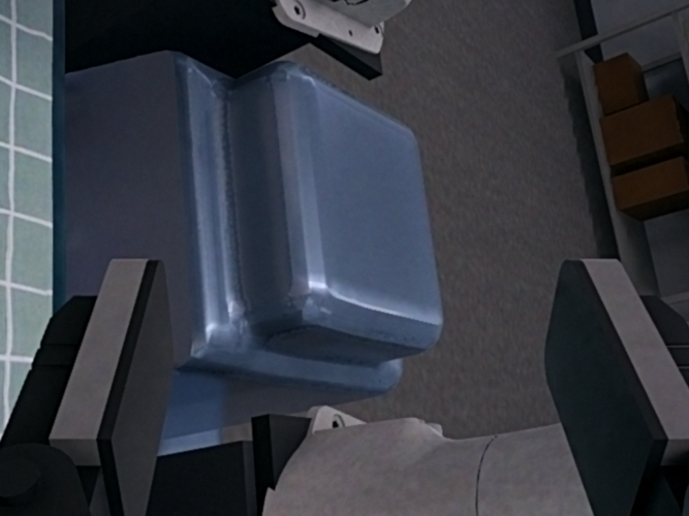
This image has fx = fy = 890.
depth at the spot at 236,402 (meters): 0.78
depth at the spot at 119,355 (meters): 0.10
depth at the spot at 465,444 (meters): 0.53
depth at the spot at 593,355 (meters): 0.11
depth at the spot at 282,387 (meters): 0.73
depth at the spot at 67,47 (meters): 0.77
